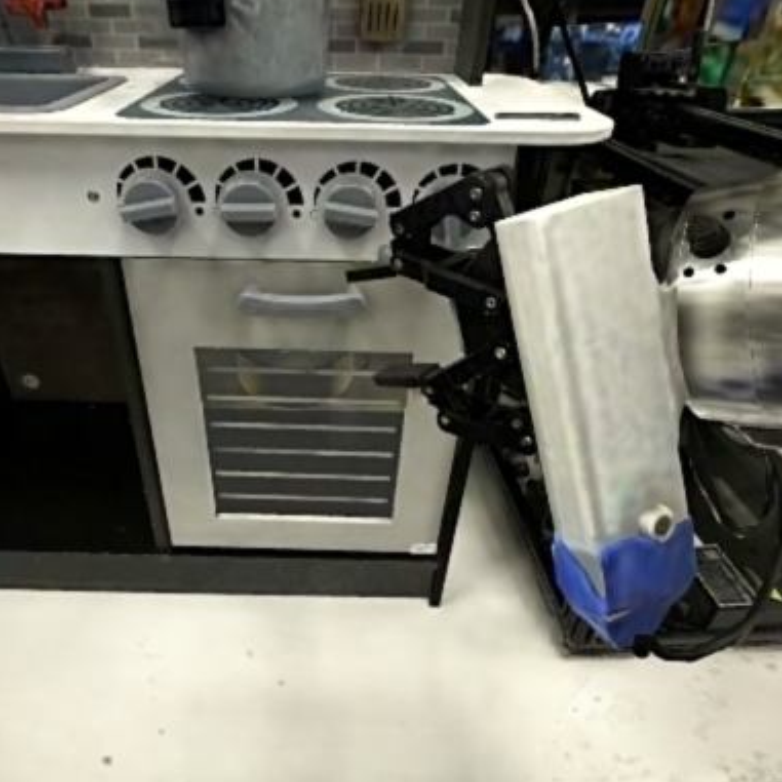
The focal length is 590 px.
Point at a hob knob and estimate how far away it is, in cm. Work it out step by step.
Location: (255, 202)
Edge pixels: (240, 235), (259, 178)
Size in pixels = sqrt((259 - 240)**2 + (235 - 178)**2) = 60 px
Actual size ~ 4.2 cm
Depth = focal length * actual size / size in pixels = 590 * 4.2 / 60 = 41.3 cm
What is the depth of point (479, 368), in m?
0.290
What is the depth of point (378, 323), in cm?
48.1
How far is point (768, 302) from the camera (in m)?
0.175
